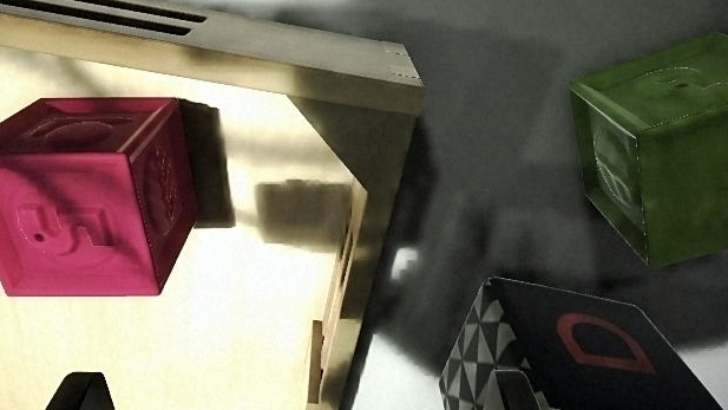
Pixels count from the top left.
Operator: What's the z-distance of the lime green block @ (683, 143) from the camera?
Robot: Looks like 15.6 centimetres.
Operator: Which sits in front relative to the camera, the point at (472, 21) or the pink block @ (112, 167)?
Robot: The pink block @ (112, 167).
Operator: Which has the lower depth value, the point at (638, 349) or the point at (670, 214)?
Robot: The point at (670, 214) is closer.
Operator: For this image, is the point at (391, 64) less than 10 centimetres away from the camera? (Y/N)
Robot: N
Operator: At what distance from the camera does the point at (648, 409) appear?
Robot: Its depth is about 18.5 centimetres.
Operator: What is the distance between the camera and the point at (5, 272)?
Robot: About 16.1 centimetres.
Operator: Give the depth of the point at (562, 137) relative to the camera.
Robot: The depth is 20.8 centimetres.
